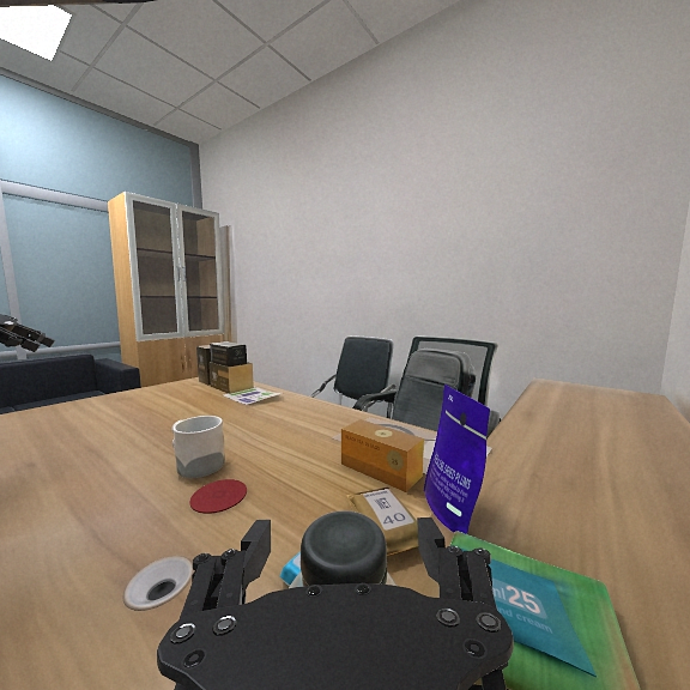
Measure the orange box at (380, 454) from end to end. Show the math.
Real size ≈ 16.6 cm
Opposite edges: (341, 442), (422, 467)
Apparent size = √((422 − 341)² + (467 − 442)²) = 85 px
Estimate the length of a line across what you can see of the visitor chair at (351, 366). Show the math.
Real size ≈ 43.2 cm
Opposite edges: (349, 335), (353, 398)
Apparent size = √((353 − 349)² + (398 − 335)²) = 63 px
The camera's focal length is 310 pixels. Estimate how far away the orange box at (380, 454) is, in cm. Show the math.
Distance = focal length × real size / apparent size = 310 × 16.6 / 85 = 60.5 cm
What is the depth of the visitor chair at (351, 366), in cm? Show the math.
Distance = focal length × real size / apparent size = 310 × 43.2 / 63 = 212.6 cm
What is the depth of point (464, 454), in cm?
46.7
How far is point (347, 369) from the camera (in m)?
2.10
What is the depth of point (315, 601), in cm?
9.0
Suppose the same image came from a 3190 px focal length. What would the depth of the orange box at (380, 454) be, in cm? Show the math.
Distance = focal length × real size / apparent size = 3190 × 16.6 / 85 = 623.0 cm
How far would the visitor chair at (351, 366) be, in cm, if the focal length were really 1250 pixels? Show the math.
Distance = focal length × real size / apparent size = 1250 × 43.2 / 63 = 857.1 cm
